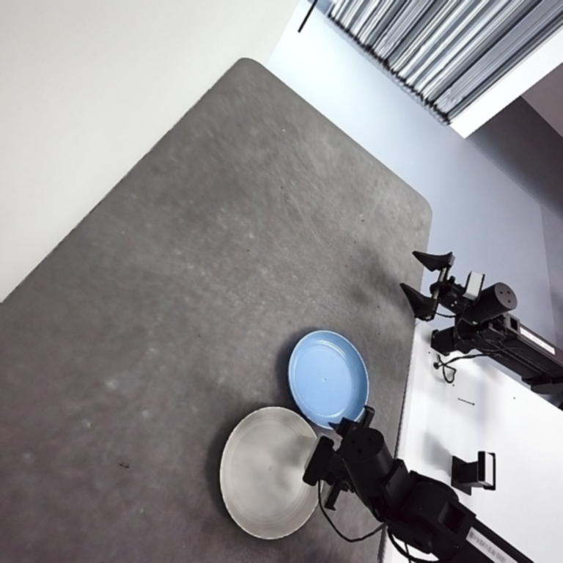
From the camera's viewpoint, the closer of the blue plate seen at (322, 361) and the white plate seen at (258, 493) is the white plate.
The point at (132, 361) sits 59.3 cm from the camera.
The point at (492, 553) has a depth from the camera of 39.0 cm.
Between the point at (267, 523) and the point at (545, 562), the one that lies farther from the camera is the point at (545, 562).
